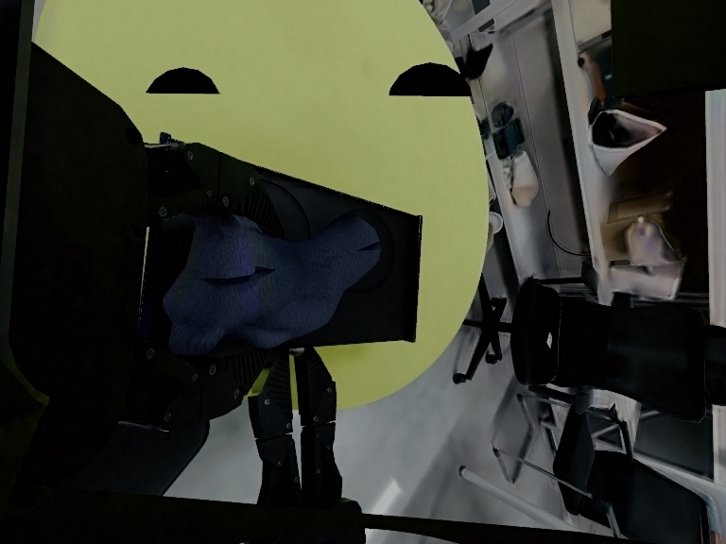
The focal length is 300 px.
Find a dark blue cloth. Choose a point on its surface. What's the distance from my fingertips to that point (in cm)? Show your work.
Where the fingertips would meet: at (265, 286), depth ~ 20.7 cm
Dark blue cloth: at (252, 306), depth ~ 15.1 cm
Forward = object depth - fingertip depth = 15.1 - 20.7 = -5.6 cm
Right of the fingertips ~ 1.2 cm
Down from the fingertips ~ 0.8 cm
Straight-line distance = sqrt(forward**2 + right**2 + down**2) = sqrt((-5.6)**2 + 1.2**2 + 0.8**2) = 5.8 cm
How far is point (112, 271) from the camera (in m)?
0.066
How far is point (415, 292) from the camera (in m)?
0.324
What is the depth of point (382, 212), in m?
0.308
